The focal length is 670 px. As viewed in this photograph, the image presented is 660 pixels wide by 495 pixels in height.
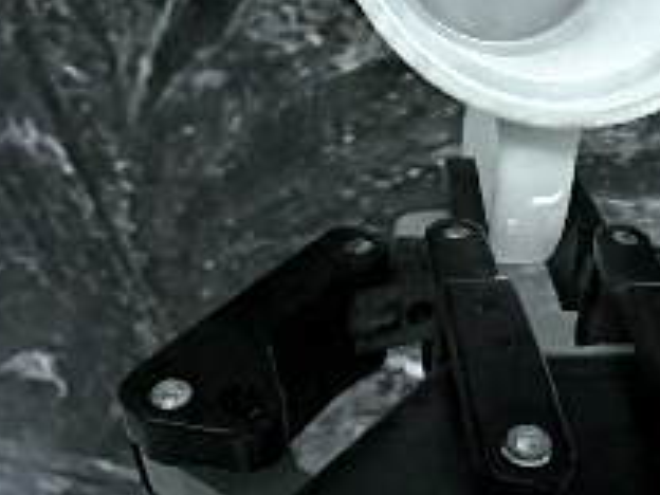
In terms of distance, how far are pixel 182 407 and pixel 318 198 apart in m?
0.16

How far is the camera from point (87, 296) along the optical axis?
267 millimetres

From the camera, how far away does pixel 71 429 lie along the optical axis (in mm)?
294

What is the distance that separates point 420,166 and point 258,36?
74 mm

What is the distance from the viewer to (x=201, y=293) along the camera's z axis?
26.0cm

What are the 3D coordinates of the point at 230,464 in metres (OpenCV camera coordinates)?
(-0.013, 0.029, 0.084)

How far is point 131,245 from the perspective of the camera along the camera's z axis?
256 millimetres

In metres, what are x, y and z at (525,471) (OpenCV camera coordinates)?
(0.021, 0.026, 0.070)

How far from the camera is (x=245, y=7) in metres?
0.22

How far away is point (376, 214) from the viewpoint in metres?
0.24

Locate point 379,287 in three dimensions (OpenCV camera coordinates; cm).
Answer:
(0.9, 0.7, 11.9)

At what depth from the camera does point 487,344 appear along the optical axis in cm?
8.9

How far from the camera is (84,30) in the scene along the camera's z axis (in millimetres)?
228

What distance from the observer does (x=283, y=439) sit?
8.7 cm
